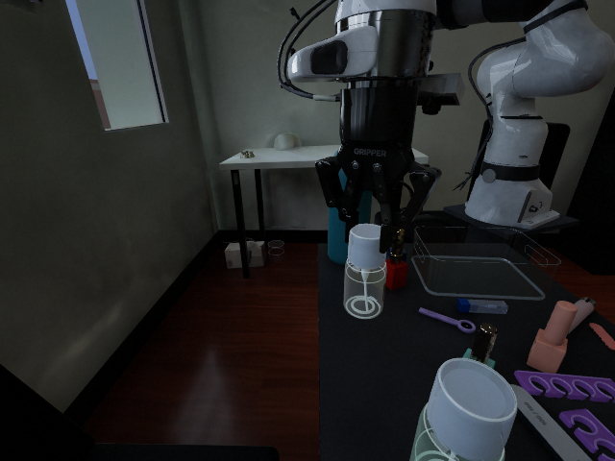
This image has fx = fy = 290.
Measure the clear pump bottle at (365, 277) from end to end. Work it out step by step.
Actual size: about 12.2 cm
Edge pixels: (362, 318), (369, 223)
Apparent size = sqrt((369 - 362)^2 + (318 - 223)^2) = 95 px
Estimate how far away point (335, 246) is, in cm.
52.4
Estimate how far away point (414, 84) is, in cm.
29.1
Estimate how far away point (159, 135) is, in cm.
151.7
